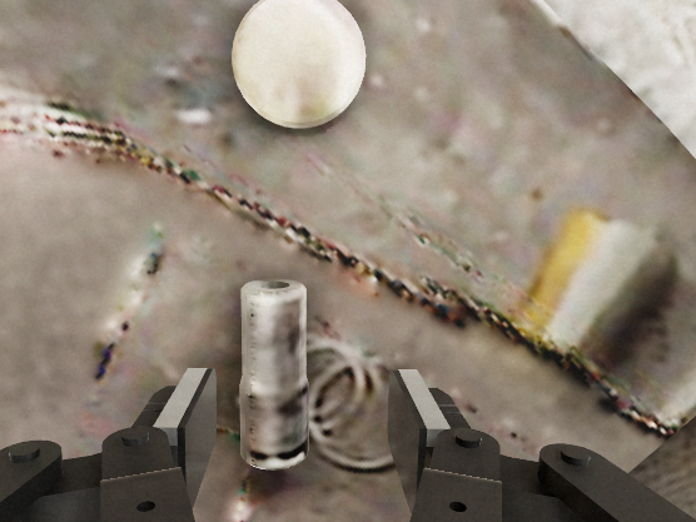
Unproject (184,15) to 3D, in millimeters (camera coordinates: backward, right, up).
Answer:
(-175, -52, 77)

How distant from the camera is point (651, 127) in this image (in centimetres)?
19.4

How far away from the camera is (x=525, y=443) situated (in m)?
0.212

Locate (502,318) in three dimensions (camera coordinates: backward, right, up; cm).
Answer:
(-20.2, 5.4, -2.0)

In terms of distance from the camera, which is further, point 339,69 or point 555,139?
point 555,139

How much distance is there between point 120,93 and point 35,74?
0.027m

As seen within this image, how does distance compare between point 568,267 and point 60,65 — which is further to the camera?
point 568,267

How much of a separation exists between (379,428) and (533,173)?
0.104 meters

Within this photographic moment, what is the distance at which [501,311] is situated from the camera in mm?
202

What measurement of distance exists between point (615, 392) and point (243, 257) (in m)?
0.142

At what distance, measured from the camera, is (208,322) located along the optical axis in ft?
0.636

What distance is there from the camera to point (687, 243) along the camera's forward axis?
0.203 m

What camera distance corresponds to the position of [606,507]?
0.093m

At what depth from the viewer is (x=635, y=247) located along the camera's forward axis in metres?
0.201

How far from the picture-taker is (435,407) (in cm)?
13.0

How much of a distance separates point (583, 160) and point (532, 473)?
0.119 meters

